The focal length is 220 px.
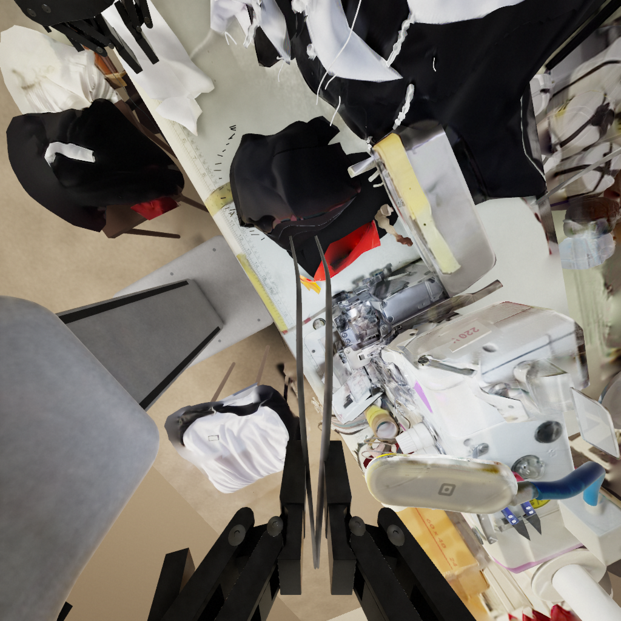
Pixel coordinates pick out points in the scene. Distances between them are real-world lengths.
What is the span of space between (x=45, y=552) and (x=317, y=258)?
36.1 centimetres

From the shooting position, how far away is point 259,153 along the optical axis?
0.852ft

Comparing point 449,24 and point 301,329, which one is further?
point 449,24

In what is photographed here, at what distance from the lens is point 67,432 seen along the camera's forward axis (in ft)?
0.524

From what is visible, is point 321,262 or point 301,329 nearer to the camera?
point 301,329

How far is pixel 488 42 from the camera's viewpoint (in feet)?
0.695

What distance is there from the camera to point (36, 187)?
492mm

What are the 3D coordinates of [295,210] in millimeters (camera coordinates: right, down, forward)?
(-18, -123, 269)

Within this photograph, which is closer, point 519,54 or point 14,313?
point 14,313

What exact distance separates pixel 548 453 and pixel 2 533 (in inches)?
15.43

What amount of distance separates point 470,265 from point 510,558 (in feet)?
1.128

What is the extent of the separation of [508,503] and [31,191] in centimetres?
90.9

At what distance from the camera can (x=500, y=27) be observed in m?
0.207

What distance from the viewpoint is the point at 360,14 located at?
181mm

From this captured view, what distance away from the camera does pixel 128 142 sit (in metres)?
0.534

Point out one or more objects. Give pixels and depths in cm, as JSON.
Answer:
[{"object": "work lamp", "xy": [450, 487], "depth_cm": 11.3}, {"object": "grey tweezers", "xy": [327, 397], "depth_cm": 7.2}, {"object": "black garments", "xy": [82, 171], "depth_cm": 46.9}]

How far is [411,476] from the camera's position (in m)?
0.109

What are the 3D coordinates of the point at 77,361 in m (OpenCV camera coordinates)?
(-0.199, 0.043, 0.188)
